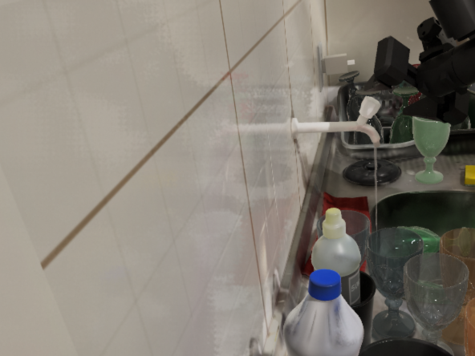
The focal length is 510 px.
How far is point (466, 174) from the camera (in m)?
1.169
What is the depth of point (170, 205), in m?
0.376
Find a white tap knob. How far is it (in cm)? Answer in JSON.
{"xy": [374, 106], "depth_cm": 86.6}
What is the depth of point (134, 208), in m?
0.320
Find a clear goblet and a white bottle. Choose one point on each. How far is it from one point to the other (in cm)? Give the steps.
Clear goblet: at (448, 278), depth ≈ 68.3 cm
White bottle: at (307, 330), depth ≈ 46.8 cm
Difference in the image plane ≈ 19.1 cm
Depth difference = 68.3 − 46.8 = 21.5 cm
Straight-line distance = √(difference in the image plane² + depth difference²) = √(19.1² + 21.5²) = 28.8 cm
